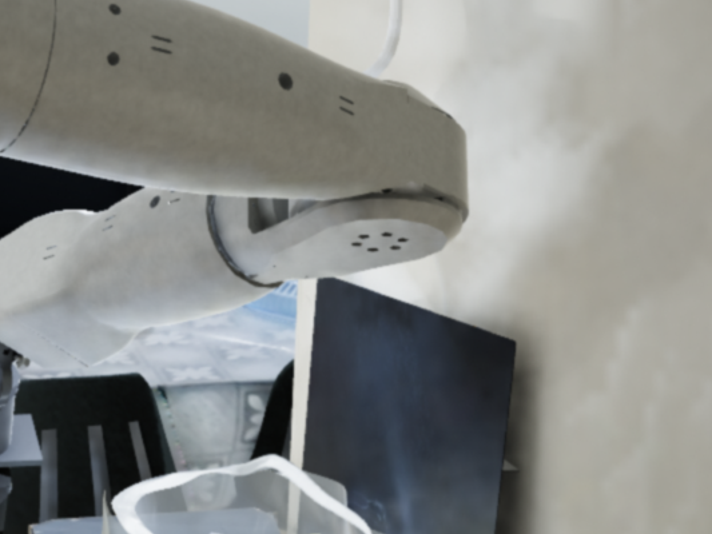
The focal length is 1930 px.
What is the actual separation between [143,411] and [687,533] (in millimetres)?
2096

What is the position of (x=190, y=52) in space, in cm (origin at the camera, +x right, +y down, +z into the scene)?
(-9.3, -12.1, 108.8)

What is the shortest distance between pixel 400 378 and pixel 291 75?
22.37 inches

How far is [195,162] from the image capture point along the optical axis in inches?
43.70

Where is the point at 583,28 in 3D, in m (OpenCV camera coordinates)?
(0.161, -0.169, 1.379)

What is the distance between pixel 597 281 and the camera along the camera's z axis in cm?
136.6

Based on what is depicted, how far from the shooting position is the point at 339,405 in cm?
179.1

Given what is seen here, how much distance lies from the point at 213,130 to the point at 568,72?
388mm

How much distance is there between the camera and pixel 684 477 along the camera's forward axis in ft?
4.120

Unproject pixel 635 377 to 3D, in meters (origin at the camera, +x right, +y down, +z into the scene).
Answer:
(0.189, 0.075, 1.316)

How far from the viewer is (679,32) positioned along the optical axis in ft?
4.105

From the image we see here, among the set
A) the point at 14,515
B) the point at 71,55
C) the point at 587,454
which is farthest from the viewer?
the point at 14,515

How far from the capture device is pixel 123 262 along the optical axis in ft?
4.482

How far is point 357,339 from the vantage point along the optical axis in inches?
69.08

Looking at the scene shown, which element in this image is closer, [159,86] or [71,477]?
[159,86]

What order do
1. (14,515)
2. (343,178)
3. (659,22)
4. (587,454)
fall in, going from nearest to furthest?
(343,178) → (659,22) → (587,454) → (14,515)

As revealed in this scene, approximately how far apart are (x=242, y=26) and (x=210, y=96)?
2.38 inches

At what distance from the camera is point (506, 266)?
59.47 inches

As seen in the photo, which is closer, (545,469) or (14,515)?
(545,469)

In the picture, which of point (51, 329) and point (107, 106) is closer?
point (107, 106)

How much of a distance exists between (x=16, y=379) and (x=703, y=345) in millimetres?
613

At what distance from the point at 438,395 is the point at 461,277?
0.100 meters

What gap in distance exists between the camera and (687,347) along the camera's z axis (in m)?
1.249
